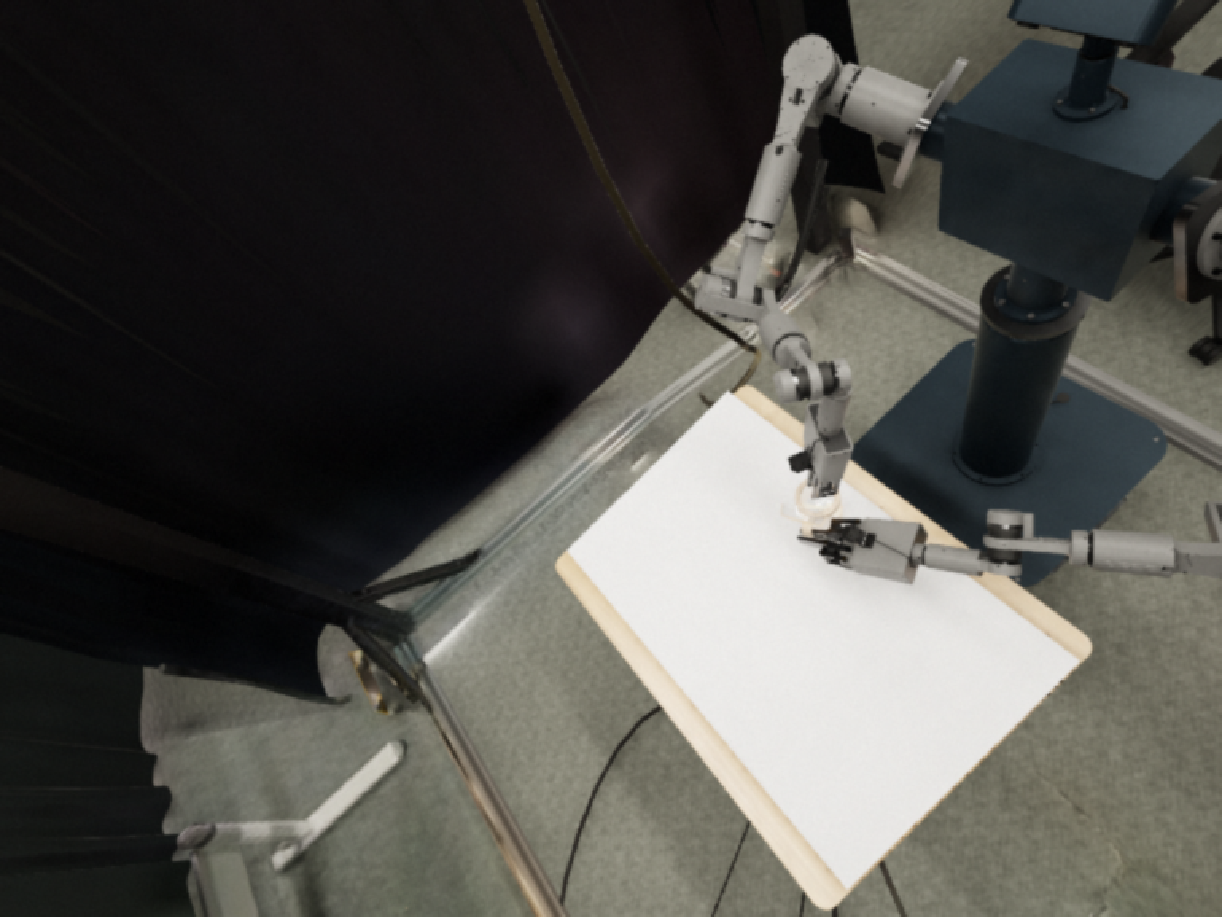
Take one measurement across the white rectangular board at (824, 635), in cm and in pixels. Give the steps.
Actual size ≈ 78.9 cm
Opposite edges: (653, 464), (964, 775)
Size in the image = √((964 − 653)² + (775 − 464)²) = 440 px
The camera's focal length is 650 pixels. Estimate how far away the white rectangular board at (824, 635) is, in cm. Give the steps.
Depth = focal length × actual size / size in the image = 650 × 78.9 / 440 = 116.6 cm
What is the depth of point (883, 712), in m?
1.078
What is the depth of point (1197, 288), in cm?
79.3
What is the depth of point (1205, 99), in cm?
75.0
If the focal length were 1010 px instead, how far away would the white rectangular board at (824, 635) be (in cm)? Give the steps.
Depth = focal length × actual size / size in the image = 1010 × 78.9 / 440 = 181.1 cm
